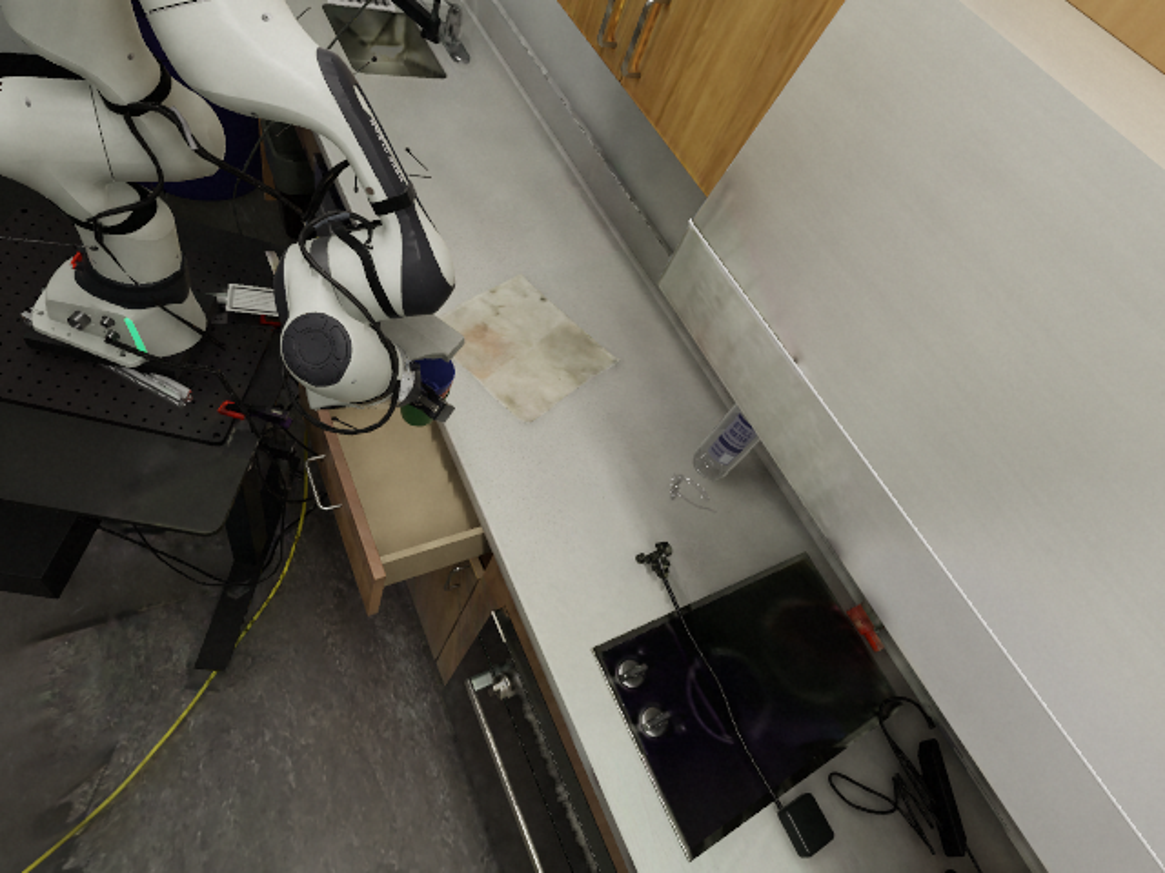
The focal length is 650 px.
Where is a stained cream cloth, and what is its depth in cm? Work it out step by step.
Location: (501, 337)
Opposite edges: (472, 298), (571, 392)
Size in pixels = sqrt((571 - 472)^2 + (392 - 298)^2) = 137 px
Physical size ≈ 28.7 cm
Depth = focal length * physical size / size in pixels = 650 * 28.7 / 137 = 136.2 cm
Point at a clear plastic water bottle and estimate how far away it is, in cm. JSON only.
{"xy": [707, 455], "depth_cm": 121.7}
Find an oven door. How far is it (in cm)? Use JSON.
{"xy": [488, 766], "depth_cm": 134.6}
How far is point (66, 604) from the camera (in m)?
1.557
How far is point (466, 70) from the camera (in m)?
1.811
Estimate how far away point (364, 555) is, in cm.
101.0
